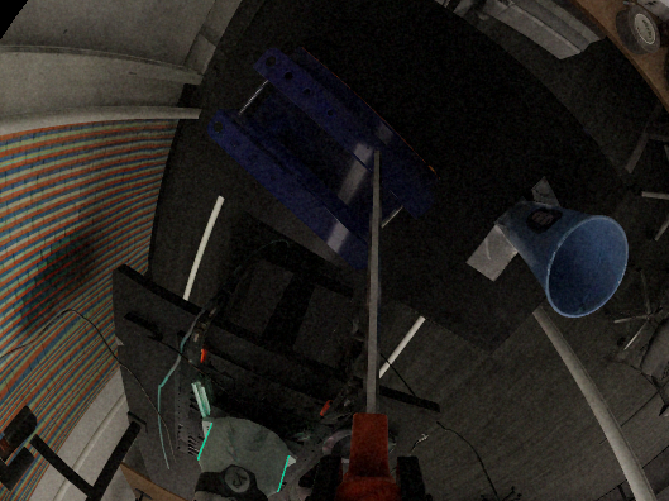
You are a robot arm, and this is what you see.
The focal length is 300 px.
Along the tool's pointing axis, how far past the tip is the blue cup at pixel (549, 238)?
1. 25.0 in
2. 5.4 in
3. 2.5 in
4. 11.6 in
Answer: 2
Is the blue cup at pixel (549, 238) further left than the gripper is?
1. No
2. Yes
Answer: 1
